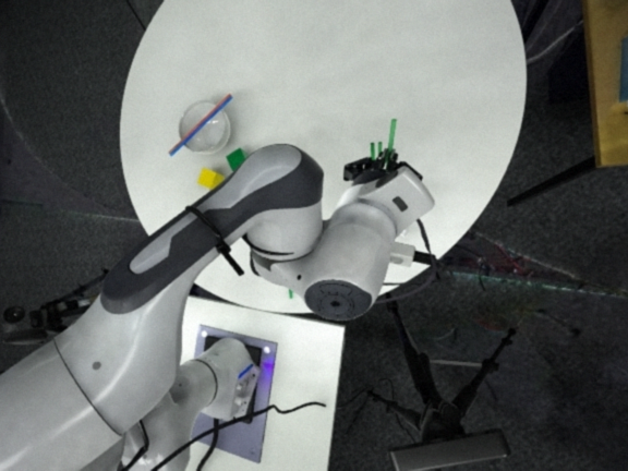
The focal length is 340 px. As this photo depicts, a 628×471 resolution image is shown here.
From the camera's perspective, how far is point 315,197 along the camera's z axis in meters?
0.363

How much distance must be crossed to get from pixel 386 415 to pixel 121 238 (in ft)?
5.731

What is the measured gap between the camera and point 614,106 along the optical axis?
77.9cm

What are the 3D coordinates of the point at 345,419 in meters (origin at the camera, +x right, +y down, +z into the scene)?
(0.138, 0.861, 1.587)

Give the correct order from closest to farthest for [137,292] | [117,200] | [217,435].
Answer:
1. [137,292]
2. [217,435]
3. [117,200]

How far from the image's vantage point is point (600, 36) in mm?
796

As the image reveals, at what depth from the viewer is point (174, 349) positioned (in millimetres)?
304

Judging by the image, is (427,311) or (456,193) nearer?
(456,193)

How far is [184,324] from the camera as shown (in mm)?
1000

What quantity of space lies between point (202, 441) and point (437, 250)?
2.773ft

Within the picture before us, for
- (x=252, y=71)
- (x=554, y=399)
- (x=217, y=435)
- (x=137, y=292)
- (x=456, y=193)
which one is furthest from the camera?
(x=554, y=399)

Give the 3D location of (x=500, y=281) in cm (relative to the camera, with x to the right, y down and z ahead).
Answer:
(78.0, 19.5, 147.6)

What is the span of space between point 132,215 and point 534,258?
6.814 ft

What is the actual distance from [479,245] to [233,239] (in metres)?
1.421

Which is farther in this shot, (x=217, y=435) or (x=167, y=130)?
(x=167, y=130)

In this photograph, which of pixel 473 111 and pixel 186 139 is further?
pixel 186 139

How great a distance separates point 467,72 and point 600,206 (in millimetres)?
978

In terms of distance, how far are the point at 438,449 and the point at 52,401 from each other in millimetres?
513

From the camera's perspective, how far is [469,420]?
1469 mm

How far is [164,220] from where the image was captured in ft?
3.413

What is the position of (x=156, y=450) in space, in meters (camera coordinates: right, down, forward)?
(-0.270, 0.367, 0.554)

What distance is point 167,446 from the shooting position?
1.855 ft

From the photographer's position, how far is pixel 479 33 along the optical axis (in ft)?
2.810
